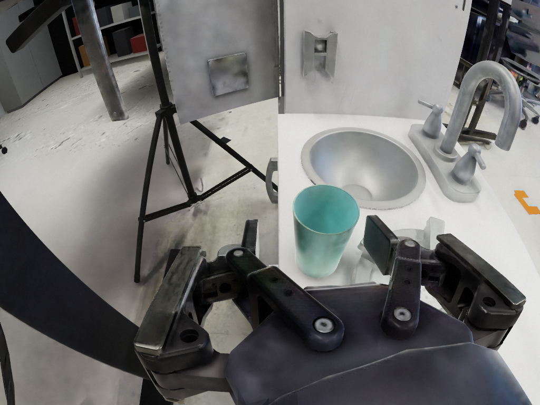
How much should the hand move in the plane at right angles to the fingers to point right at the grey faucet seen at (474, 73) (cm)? Move 20.2 cm right and 13.4 cm up.
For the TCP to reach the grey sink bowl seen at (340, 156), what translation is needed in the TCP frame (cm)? Move the gripper 8.3 cm right, 0.2 cm up and 23.2 cm forward.
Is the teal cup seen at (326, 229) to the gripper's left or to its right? Right, I think.
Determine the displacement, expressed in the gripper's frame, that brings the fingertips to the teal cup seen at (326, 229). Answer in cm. In the end effector's own frame, reaching the teal cup seen at (326, 229) takes a move of 2.3 cm right, 2.7 cm down and 4.9 cm forward.
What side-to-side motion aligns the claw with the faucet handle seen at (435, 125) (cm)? Estimate: 21.3 cm right.
